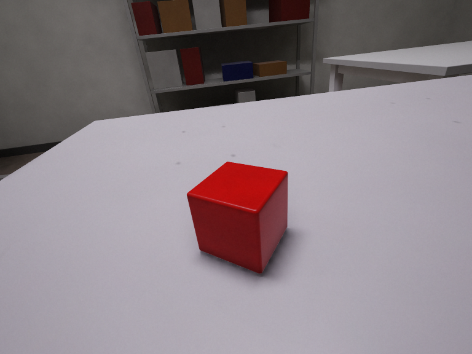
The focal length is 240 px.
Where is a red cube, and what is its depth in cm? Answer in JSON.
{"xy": [244, 238], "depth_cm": 11.3}
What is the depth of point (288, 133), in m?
0.299
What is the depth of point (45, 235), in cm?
16.6
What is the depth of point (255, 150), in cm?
26.1
